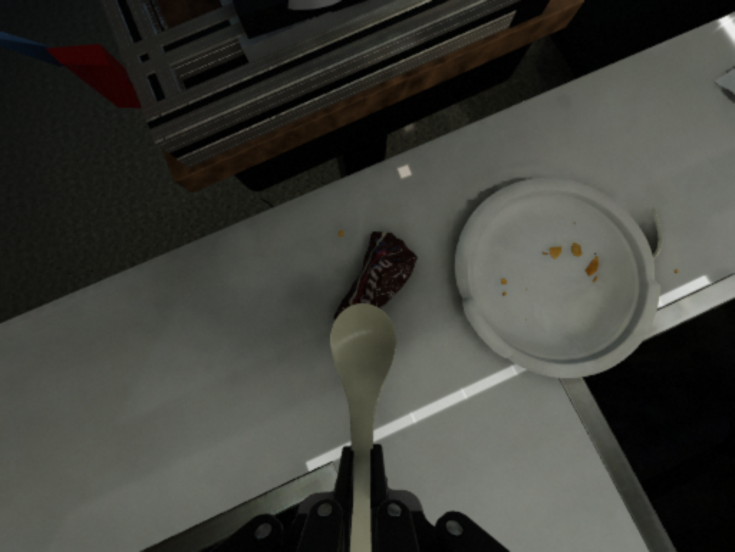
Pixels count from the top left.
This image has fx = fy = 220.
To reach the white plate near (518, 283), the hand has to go right.
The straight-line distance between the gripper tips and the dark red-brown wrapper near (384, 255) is 5.0 inches.
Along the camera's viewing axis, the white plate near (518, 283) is 7.0 inches out.
